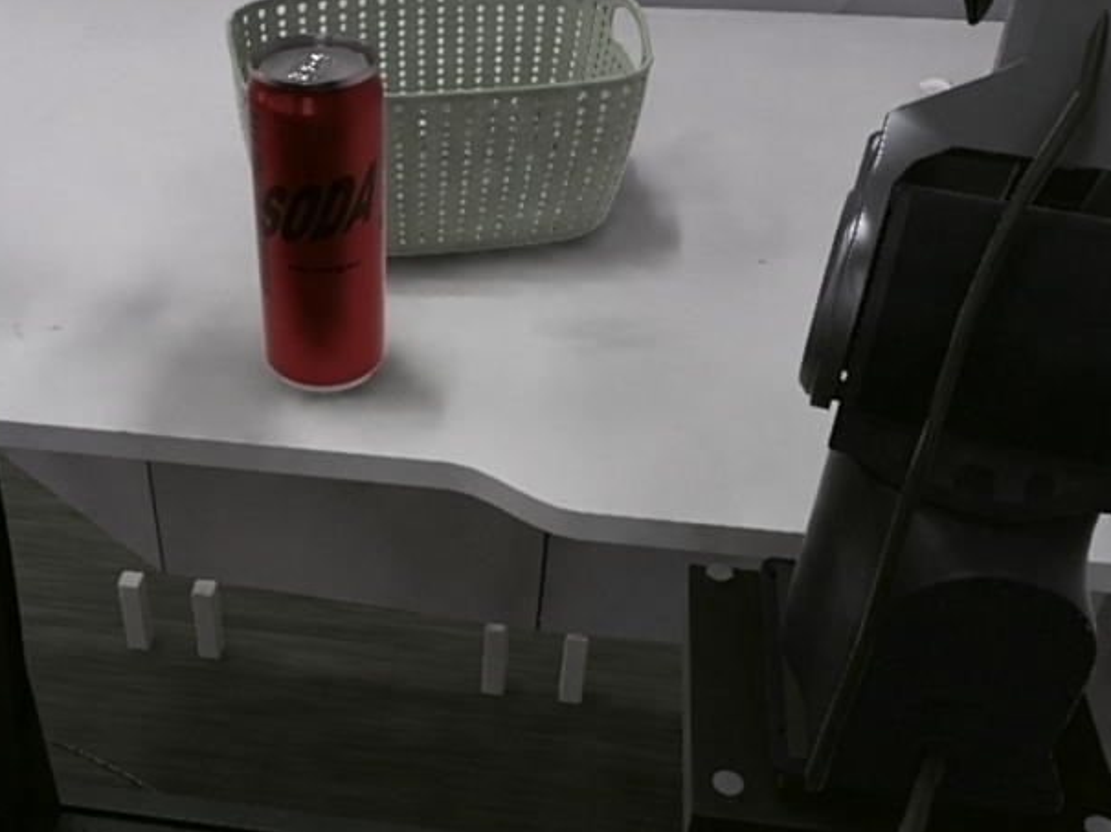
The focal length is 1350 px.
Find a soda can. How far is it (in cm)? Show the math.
Location: (333, 146)
Opposite edges: (315, 33), (315, 390)
Size in the image = 390 - 33 = 357 px
Real size ≈ 15.1 cm
Distance from the camera = focal length × real size / size in the image = 1350 × 15.1 / 357 = 57.1 cm
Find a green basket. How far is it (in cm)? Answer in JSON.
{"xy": [471, 204], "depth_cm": 68.8}
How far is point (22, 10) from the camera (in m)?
1.01
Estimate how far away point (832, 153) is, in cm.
80.3
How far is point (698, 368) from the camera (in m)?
0.63
